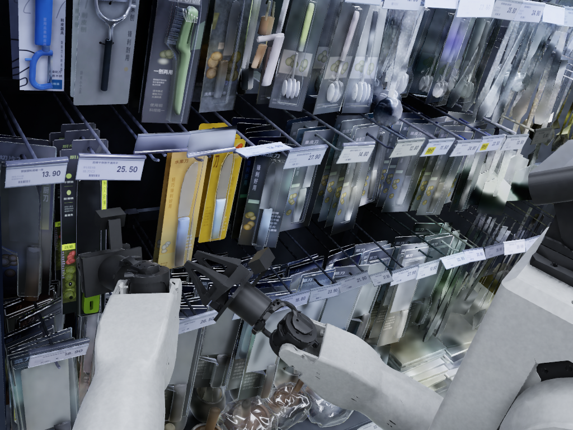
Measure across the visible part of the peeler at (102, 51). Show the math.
Real size ≈ 9.0 cm
Endpoints: (76, 50), (133, 54)
Size in pixels = √((133 − 76)² + (54 − 50)²) = 57 px
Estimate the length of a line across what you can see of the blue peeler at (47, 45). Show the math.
Real size ≈ 6.6 cm
Endpoints: (19, 45), (64, 45)
Size in pixels = 64 − 19 = 45 px
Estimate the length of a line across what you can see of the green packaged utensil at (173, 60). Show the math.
Real size ≈ 8.5 cm
Endpoints: (149, 57), (198, 64)
Size in pixels = √((198 − 149)² + (64 − 57)²) = 49 px
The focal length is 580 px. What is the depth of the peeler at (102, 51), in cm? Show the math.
Depth = focal length × real size / size in pixels = 580 × 9.0 / 57 = 91.6 cm
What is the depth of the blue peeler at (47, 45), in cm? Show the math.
Depth = focal length × real size / size in pixels = 580 × 6.6 / 45 = 85.1 cm
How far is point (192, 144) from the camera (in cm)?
94.5
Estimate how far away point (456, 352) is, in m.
2.065
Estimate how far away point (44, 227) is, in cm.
98.5
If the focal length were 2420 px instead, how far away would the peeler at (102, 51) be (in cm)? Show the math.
Depth = focal length × real size / size in pixels = 2420 × 9.0 / 57 = 382.1 cm
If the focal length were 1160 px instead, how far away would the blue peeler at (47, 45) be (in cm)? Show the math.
Depth = focal length × real size / size in pixels = 1160 × 6.6 / 45 = 170.1 cm
